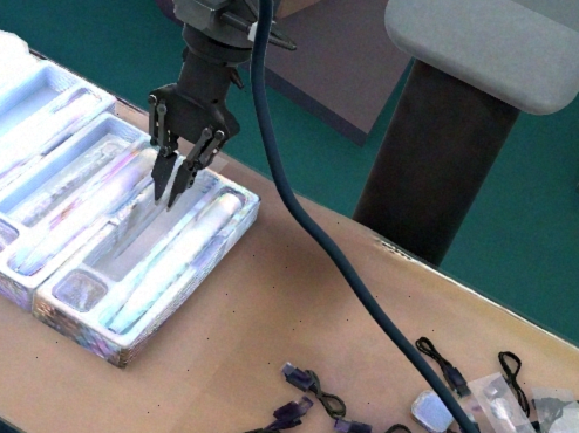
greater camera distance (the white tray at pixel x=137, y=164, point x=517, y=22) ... The white tray at pixel x=137, y=164.
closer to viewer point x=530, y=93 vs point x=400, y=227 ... Point x=530, y=93.
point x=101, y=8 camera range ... 262 centimetres.
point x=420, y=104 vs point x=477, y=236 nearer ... Point x=420, y=104.
